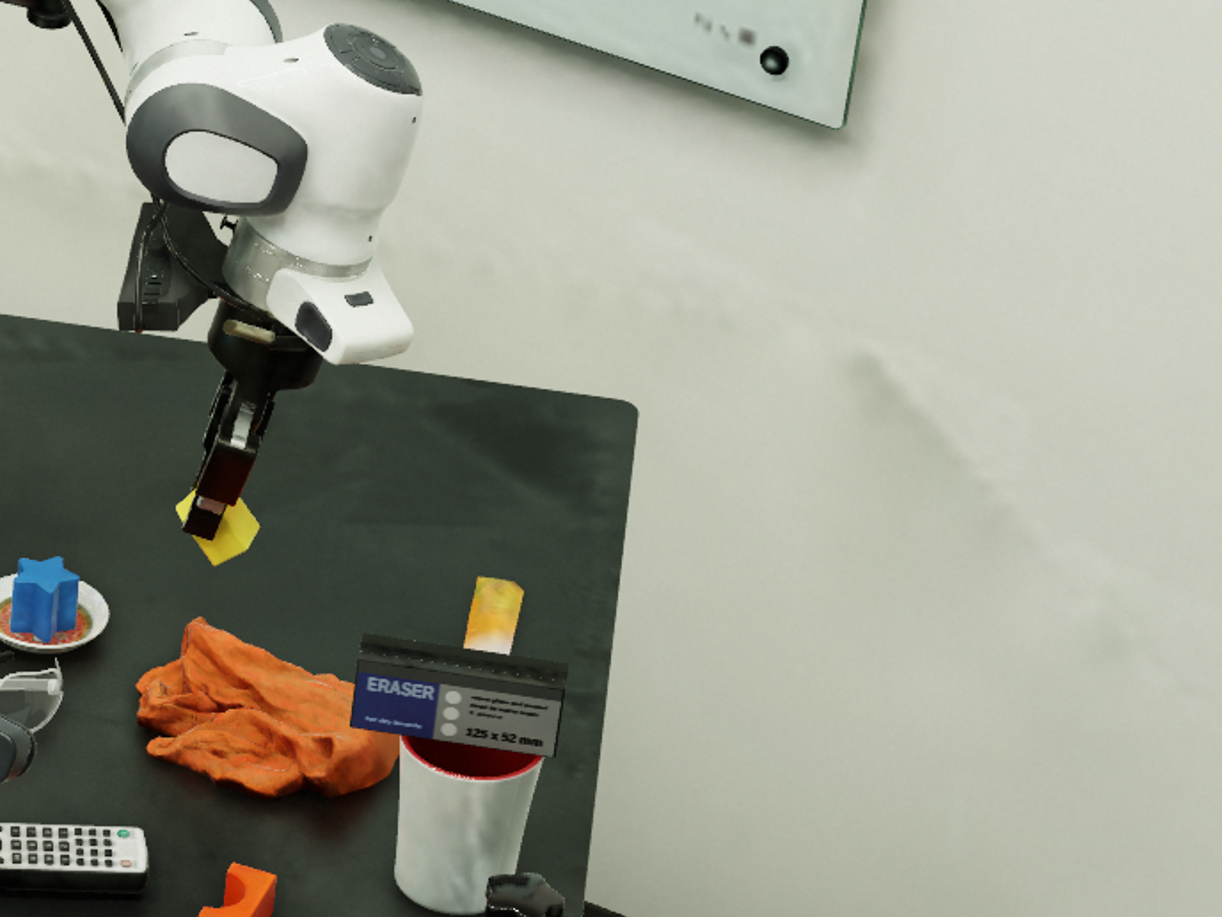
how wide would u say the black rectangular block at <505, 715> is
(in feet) ~0.2ft
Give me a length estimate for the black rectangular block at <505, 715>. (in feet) ~0.4ft
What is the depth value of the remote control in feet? ~11.7ft
